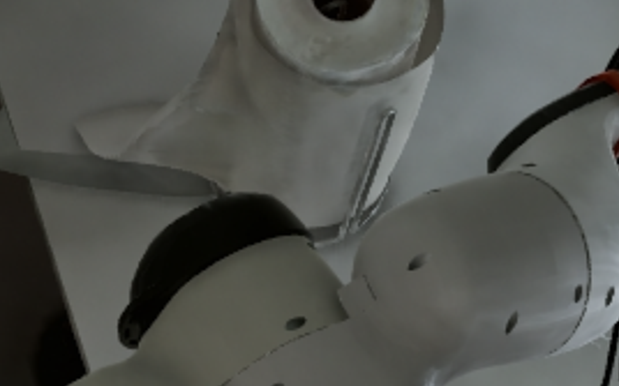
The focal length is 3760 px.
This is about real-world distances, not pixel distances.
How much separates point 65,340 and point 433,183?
0.781 metres

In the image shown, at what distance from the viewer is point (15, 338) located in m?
3.511

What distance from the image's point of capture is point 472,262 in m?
2.053

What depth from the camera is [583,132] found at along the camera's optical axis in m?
2.201

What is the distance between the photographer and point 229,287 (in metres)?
2.070

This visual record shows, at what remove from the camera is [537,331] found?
6.868 ft

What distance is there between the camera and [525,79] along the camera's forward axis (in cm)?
284.1

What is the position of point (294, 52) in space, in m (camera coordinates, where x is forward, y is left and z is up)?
(2.518, 0.010, 0.094)

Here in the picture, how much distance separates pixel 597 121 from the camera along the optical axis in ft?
7.295

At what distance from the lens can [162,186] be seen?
9.111 feet

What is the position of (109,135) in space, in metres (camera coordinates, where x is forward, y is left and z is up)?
(2.749, 0.146, 0.042)

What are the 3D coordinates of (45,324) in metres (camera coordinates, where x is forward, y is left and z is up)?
(3.519, 0.247, -0.123)

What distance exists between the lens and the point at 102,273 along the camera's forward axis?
274.9cm

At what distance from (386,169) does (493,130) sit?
14.2cm
